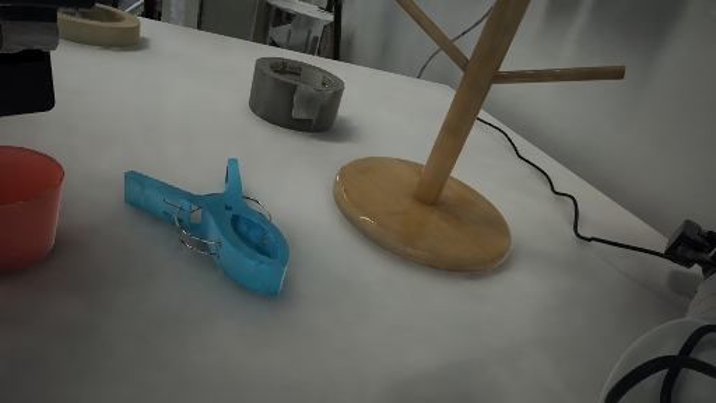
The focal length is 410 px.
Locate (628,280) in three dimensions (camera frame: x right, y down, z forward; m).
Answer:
(0.248, 0.072, 0.379)

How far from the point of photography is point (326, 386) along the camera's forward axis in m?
0.197

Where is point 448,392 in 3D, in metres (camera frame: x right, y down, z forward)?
(0.047, 0.099, 0.214)

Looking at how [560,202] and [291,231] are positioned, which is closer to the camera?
[291,231]

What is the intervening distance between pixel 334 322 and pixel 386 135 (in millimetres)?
331

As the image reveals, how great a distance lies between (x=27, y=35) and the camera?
13.2 centimetres

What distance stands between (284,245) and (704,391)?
21.1 cm

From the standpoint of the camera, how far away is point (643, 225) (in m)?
0.514

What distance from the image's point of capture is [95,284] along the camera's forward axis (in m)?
0.208

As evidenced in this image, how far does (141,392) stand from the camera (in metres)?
0.170

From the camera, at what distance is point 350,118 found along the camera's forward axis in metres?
0.537

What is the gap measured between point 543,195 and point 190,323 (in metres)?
0.435

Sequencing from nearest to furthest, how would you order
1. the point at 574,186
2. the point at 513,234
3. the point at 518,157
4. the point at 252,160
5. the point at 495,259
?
1. the point at 495,259
2. the point at 252,160
3. the point at 513,234
4. the point at 574,186
5. the point at 518,157

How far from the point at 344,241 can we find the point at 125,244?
14.0cm

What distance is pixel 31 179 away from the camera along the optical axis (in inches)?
8.66

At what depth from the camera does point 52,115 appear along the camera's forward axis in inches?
13.03

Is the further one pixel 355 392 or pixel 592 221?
pixel 592 221
